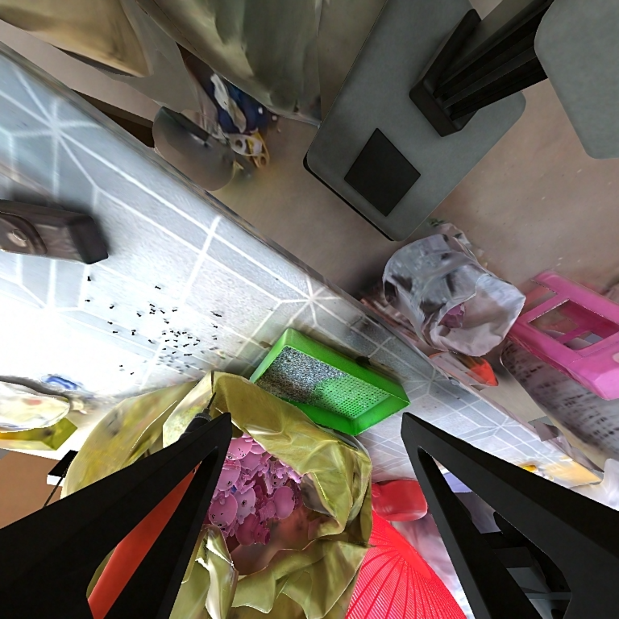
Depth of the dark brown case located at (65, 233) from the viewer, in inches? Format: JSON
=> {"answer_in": 7.0}
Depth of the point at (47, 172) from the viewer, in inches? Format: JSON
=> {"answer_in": 6.9}
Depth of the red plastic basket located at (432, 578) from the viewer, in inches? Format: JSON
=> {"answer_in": 20.5}
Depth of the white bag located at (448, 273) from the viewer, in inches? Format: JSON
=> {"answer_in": 25.1}
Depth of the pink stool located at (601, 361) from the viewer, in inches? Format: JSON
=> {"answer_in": 28.5}
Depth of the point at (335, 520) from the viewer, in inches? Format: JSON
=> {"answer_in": 15.9}
